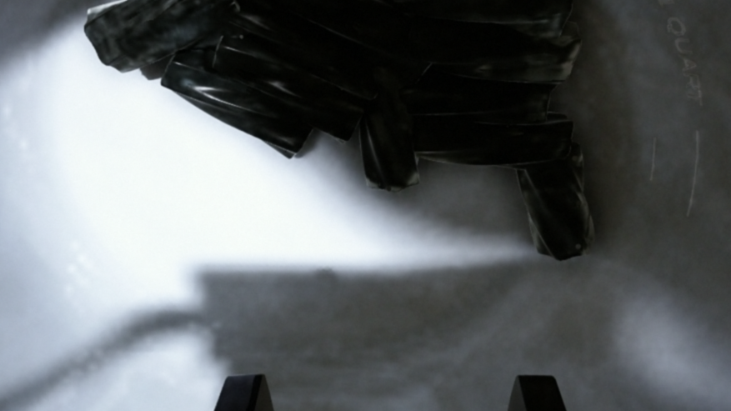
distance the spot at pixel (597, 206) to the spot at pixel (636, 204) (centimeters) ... 1.5
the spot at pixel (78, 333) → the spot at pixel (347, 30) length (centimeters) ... 14.6
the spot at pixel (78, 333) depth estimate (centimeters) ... 17.7
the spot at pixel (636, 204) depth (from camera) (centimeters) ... 14.0
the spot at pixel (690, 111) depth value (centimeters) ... 10.9
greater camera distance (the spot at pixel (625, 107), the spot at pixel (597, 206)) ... spot at pixel (597, 206)
